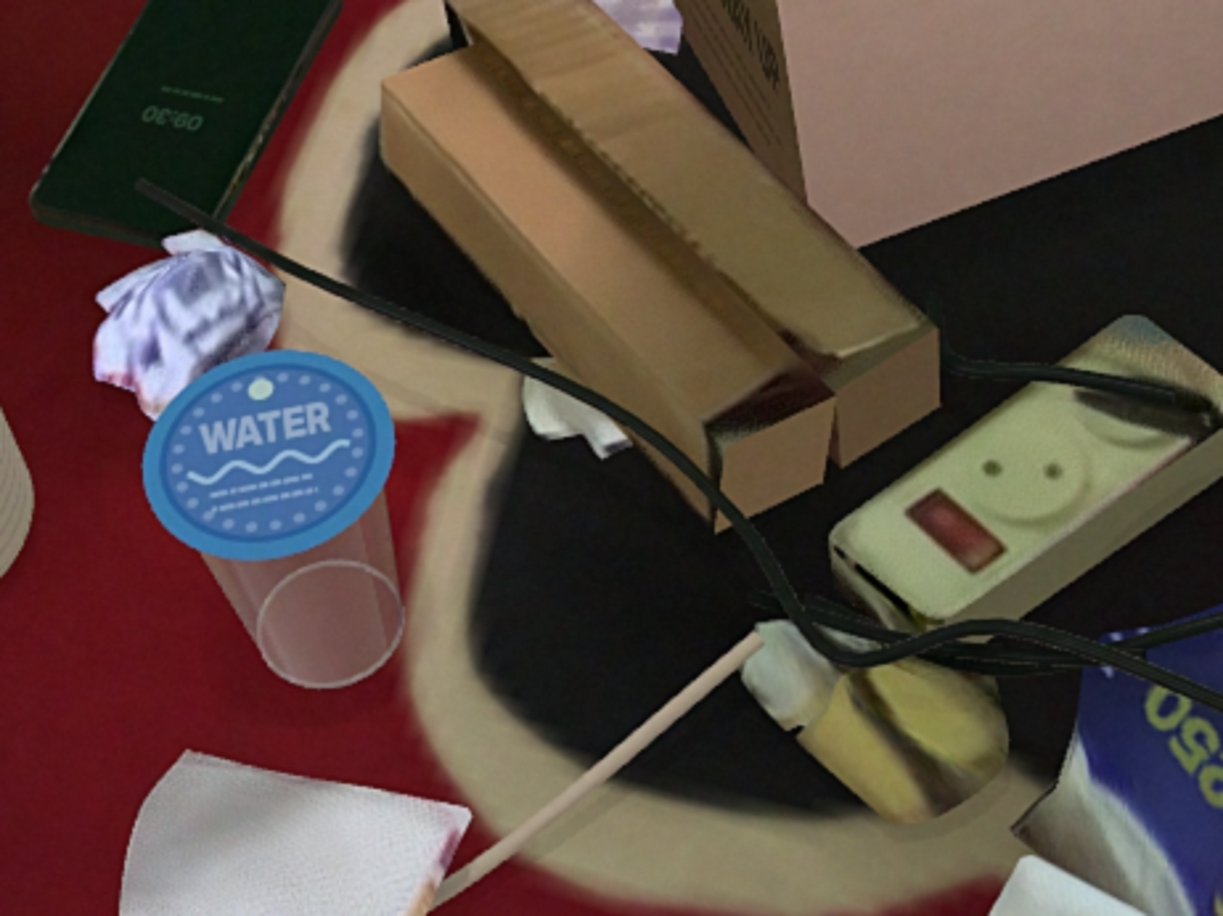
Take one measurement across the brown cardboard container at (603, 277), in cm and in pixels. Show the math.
Real span ≈ 6.2 cm
Edge pixels: (540, 342), (662, 219)
Span in the image = sqrt((662 - 540)^2 + (342 - 219)^2) = 173 px
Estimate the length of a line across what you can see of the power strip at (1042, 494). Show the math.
Real span ≈ 6.0 cm
Edge pixels: (985, 415), (1094, 566)
Span in the image = sqrt((1094 - 985)^2 + (566 - 415)^2) = 186 px
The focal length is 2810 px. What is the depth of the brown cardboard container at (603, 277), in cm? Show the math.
Depth = focal length * real span / span in the image = 2810 * 6.2 / 173 = 100.7 cm
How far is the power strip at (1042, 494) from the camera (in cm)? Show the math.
Depth = focal length * real span / span in the image = 2810 * 6.0 / 186 = 90.6 cm
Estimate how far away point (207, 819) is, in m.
0.895
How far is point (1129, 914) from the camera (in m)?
0.775
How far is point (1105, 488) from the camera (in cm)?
90.0
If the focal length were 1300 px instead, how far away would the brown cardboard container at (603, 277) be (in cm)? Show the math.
Depth = focal length * real span / span in the image = 1300 * 6.2 / 173 = 46.6 cm
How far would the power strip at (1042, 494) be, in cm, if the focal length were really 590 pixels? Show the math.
Depth = focal length * real span / span in the image = 590 * 6.0 / 186 = 19.0 cm
